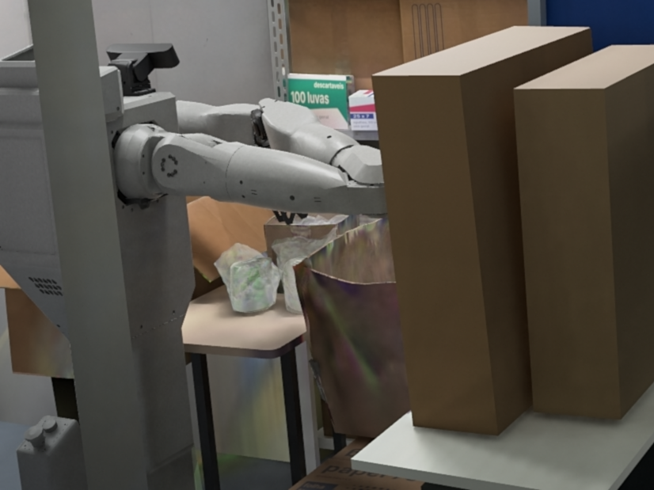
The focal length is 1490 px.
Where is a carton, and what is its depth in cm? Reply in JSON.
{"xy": [608, 189], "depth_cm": 234.1}
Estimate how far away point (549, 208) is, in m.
2.389
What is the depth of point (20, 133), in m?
2.817
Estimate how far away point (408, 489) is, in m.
2.945
